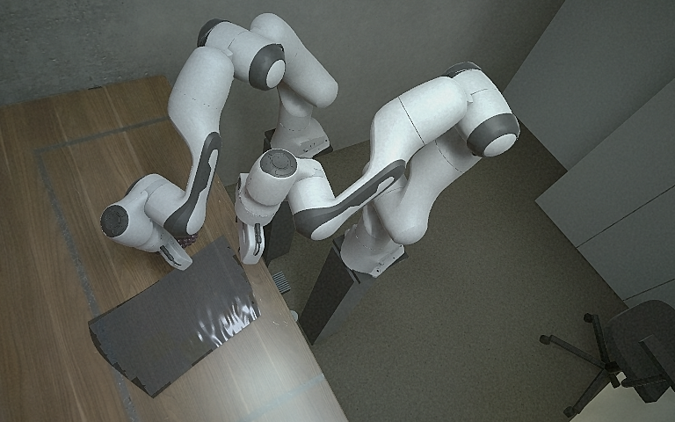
Query: Camera distance of the surface at (x=19, y=210)?
Result: 1.21m
Query: Would you say the surface at (x=250, y=93) is behind the plastic wrap seen at (x=156, y=334), depth-wise, from the camera's view?
Result: Yes
Query: depth from camera for the surface at (x=359, y=40)
Result: 2.02m
Query: Where along the depth axis is the surface at (x=397, y=371), counting from the camera?
Result: 2.07m
Query: From where this photo was taken, how far away is the surface at (x=298, y=28)?
Result: 1.77m
Query: closest to cam between the surface at (x=157, y=259) and the surface at (x=381, y=121)?
Result: The surface at (x=381, y=121)
